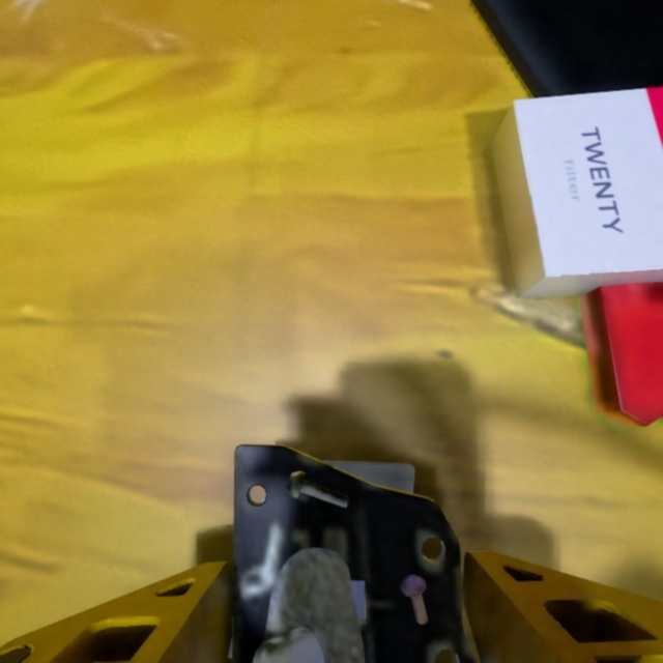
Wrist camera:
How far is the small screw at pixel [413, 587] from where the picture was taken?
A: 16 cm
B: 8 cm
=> B
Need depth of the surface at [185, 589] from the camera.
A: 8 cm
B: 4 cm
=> A
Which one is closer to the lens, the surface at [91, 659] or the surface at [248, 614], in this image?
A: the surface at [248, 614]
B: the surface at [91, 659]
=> B
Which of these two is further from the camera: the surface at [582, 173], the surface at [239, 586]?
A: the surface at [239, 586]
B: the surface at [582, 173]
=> B
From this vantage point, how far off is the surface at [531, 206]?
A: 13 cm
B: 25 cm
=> A
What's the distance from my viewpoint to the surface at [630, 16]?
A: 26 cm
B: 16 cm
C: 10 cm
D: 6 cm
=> B
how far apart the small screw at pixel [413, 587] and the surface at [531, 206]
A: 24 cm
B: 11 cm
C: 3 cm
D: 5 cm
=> B
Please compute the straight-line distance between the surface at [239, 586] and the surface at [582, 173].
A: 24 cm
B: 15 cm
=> B
